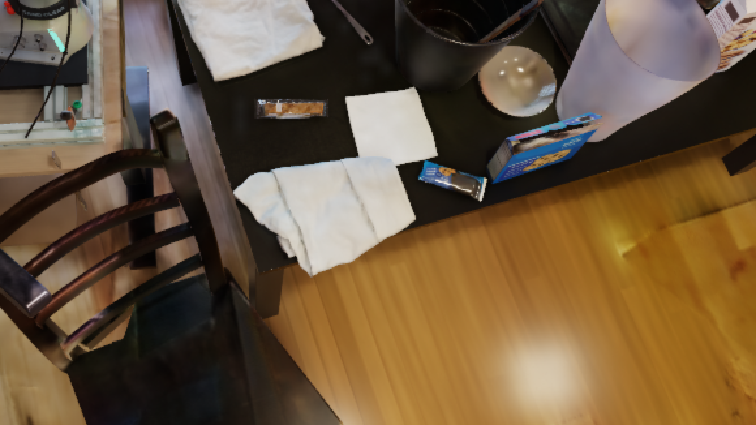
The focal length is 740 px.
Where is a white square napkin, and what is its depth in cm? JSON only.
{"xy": [395, 134], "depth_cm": 156.9}
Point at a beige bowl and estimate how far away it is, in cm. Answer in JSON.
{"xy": [522, 80], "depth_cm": 163.5}
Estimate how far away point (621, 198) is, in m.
2.43
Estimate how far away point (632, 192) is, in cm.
244.6
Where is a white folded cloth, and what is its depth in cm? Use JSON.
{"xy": [343, 207], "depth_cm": 148.5}
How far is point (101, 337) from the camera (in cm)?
173.5
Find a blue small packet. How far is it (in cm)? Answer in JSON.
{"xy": [476, 187], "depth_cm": 154.0}
